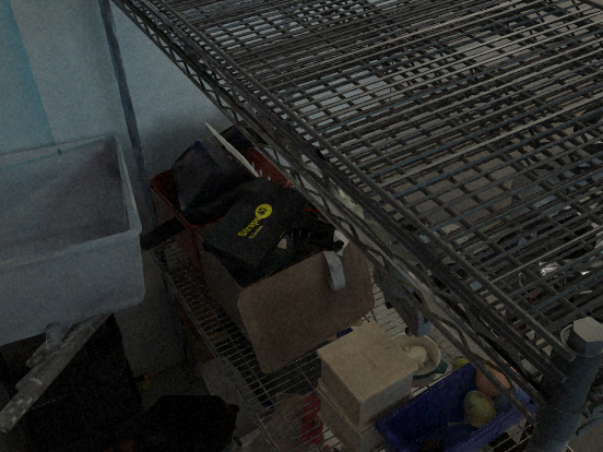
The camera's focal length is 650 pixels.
### Would the black box located at (244, 229) be farther from the viewpoint than the wooden box located at (370, 366)? Write 1 for yes and 0 for no.
1

### Can you estimate how far the white strap located at (334, 264) is from the black box located at (244, 229)? Answer in feet. Number only.
0.8

### The white strap located at (334, 264) is how far from the camera? Answer in feet. Number only.
5.2

